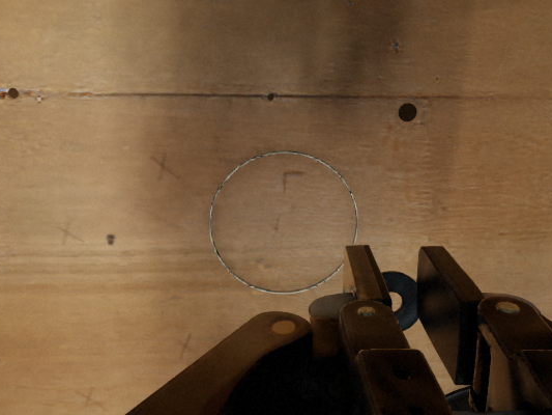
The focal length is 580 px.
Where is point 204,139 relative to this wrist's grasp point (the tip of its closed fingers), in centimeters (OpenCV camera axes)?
(-7.1, -5.5, 12.3)

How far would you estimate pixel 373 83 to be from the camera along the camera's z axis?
0.288 m

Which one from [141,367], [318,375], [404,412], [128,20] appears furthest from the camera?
[141,367]

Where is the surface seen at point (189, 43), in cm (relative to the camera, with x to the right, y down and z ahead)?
(-4.2, -8.0, 28.0)

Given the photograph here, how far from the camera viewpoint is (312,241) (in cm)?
31.0

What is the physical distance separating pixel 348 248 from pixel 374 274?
0.018m

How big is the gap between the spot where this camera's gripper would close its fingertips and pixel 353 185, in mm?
136

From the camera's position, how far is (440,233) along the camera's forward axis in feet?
1.020

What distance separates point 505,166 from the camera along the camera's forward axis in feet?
0.988

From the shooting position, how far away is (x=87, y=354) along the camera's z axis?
327 millimetres

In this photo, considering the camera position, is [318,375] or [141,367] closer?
[318,375]

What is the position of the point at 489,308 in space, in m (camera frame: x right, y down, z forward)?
(0.045, 0.022, 0.124)

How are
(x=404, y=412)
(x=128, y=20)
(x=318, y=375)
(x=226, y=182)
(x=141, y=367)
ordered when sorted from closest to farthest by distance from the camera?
1. (x=404, y=412)
2. (x=318, y=375)
3. (x=128, y=20)
4. (x=226, y=182)
5. (x=141, y=367)

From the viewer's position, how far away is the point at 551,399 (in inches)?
3.49

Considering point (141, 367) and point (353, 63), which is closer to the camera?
point (353, 63)

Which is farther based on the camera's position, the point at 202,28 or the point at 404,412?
the point at 202,28

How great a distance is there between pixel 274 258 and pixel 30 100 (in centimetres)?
14.9

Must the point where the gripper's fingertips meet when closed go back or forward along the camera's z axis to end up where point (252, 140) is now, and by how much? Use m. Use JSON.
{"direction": "forward", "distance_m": 0.124}

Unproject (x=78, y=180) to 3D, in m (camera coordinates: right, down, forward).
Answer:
(-0.103, -0.014, 0.298)

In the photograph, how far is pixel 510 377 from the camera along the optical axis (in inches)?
4.16

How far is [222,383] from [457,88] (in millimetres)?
232

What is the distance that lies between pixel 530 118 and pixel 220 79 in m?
0.158

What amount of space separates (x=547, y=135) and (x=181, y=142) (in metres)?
0.187

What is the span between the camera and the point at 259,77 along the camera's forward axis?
285 mm

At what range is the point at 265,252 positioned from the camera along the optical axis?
0.312m

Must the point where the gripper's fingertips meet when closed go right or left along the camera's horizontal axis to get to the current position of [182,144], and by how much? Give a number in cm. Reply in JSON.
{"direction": "left", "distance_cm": 8.2}

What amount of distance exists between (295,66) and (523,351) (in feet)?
0.685
